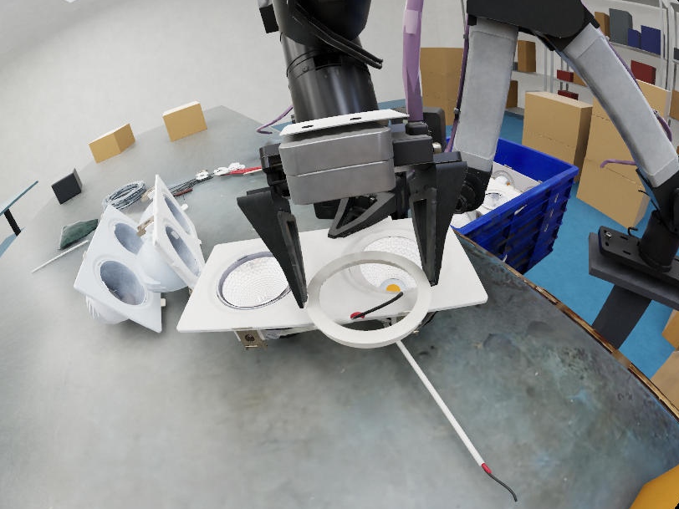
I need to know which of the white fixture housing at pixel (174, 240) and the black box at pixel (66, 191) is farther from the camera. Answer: the black box
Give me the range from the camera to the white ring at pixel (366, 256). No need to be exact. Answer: 23 cm
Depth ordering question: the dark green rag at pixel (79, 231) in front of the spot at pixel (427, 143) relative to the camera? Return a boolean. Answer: false
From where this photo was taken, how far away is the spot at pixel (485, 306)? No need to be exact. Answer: 35 cm
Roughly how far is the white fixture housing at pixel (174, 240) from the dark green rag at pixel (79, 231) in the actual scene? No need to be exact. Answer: 56 cm
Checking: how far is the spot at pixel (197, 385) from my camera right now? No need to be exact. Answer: 30 cm
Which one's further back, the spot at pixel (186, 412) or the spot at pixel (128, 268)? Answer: the spot at pixel (128, 268)
